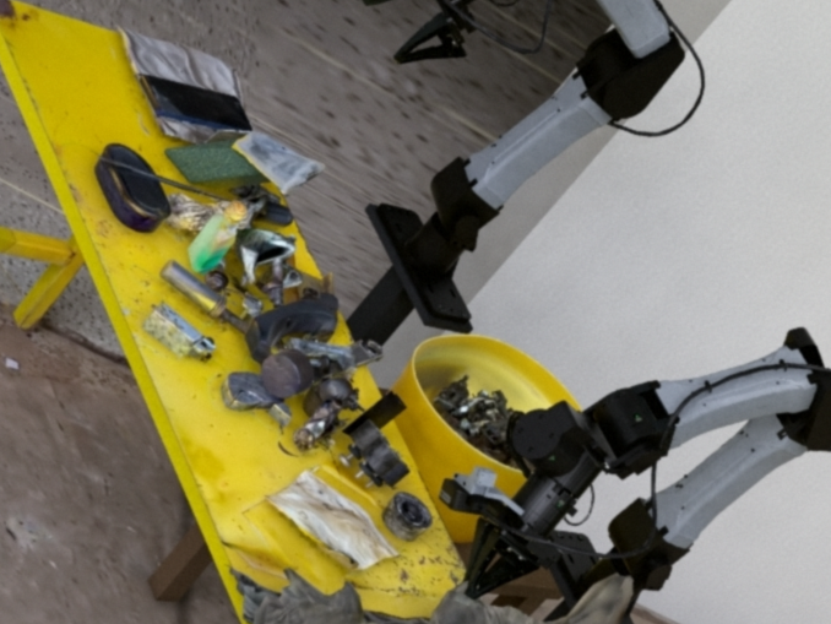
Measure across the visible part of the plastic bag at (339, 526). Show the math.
Real size: about 12.9 cm
Edge pixels: (291, 483), (378, 561)
Size in pixels = sqrt((378 - 291)^2 + (561 - 483)^2) = 117 px
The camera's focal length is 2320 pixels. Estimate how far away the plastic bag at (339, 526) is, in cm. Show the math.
Depth = focal length * real size / size in pixels = 2320 * 12.9 / 117 = 255.8 cm
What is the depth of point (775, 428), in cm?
263.0
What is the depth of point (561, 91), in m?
2.916
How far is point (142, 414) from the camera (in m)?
3.377
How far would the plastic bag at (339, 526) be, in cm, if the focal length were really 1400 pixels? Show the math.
Depth = focal length * real size / size in pixels = 1400 * 12.9 / 117 = 154.4 cm
